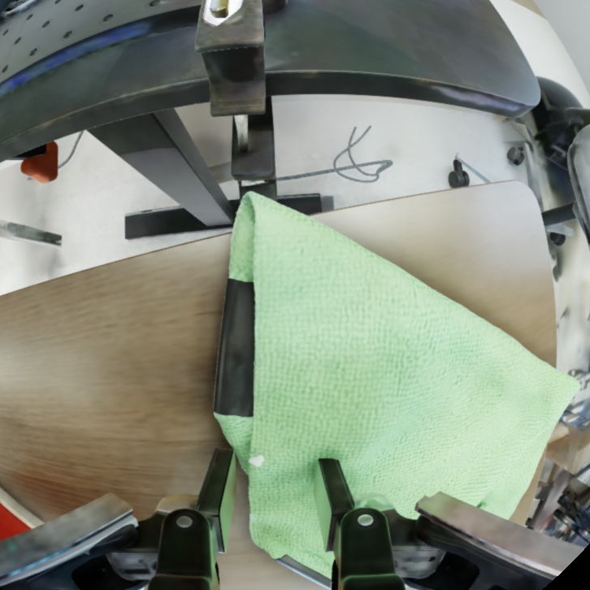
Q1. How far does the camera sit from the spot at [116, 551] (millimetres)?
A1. Estimated at 42 mm.

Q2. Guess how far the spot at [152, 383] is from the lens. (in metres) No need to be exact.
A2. Approximately 0.10 m.

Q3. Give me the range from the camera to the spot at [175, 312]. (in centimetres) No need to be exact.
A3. Roughly 10 cm.

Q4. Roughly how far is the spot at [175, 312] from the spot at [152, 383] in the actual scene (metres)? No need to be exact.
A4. Straight line: 0.03 m.

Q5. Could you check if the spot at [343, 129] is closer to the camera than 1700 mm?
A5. yes

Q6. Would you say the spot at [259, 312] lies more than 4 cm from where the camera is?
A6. yes

